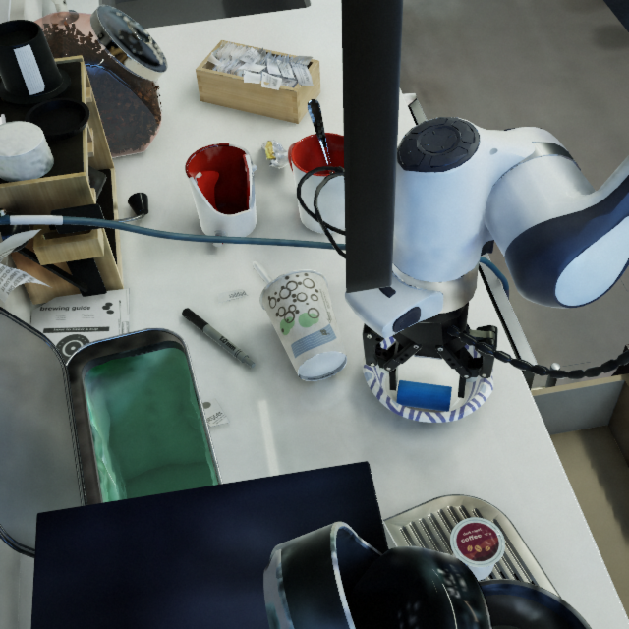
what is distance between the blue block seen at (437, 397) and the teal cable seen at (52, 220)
A string stretched from the blue block seen at (437, 397) to the teal cable seen at (52, 220) would measure 46.2 cm.

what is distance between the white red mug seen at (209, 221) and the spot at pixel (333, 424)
A string stretched from the white red mug seen at (209, 221) to the spot at pixel (333, 424) would measure 34.8 cm.

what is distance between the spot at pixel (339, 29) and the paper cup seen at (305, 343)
A string stretched from the spot at pixel (339, 29) to the paper cup seen at (305, 343) would measure 77.0 cm.

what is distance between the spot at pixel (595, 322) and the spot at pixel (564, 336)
A string stretched from the spot at pixel (595, 322) to the spot at pixel (564, 336) would measure 9.4 cm.

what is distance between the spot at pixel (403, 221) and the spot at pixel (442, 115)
A string stretched from the spot at pixel (403, 221) to the spot at pixel (442, 115) would measure 213.2 cm.

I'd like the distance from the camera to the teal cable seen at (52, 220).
The camera sees the teal cable seen at (52, 220) at a depth of 92.5 cm.

